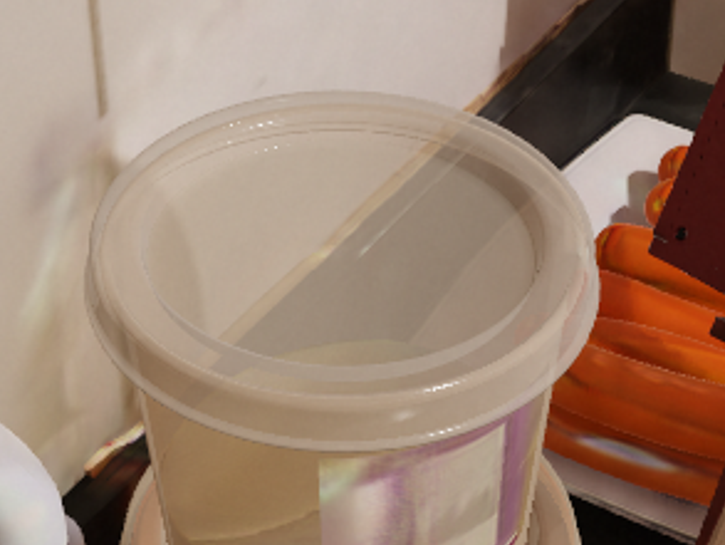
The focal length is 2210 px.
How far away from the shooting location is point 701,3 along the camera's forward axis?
3.574 ft

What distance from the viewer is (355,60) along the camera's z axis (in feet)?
2.608

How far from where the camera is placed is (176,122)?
704 millimetres

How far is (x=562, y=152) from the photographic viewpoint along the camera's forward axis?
0.959 meters

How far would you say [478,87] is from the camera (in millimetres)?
896

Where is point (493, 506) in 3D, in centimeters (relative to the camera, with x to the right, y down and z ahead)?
(3.5, 6.2, 59.2)

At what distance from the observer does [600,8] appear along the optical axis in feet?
3.138

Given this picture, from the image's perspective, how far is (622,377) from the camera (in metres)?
0.820

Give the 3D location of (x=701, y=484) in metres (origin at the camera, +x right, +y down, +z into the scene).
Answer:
(0.123, 0.077, 0.813)

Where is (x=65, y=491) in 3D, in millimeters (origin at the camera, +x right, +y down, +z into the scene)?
(-97, 72, 721)

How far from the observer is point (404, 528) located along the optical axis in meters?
0.576

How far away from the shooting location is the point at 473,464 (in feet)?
1.876
